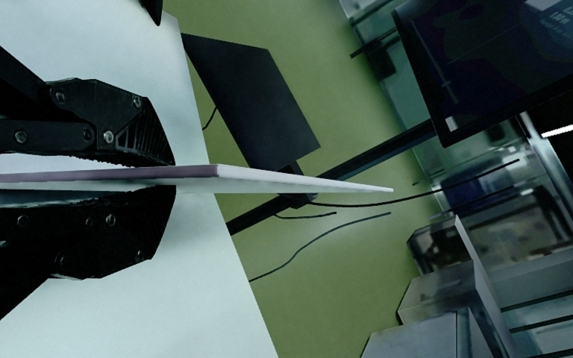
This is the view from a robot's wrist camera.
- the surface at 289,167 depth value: 0.782 m
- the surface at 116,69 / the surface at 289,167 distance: 0.420 m
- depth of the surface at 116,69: 0.430 m
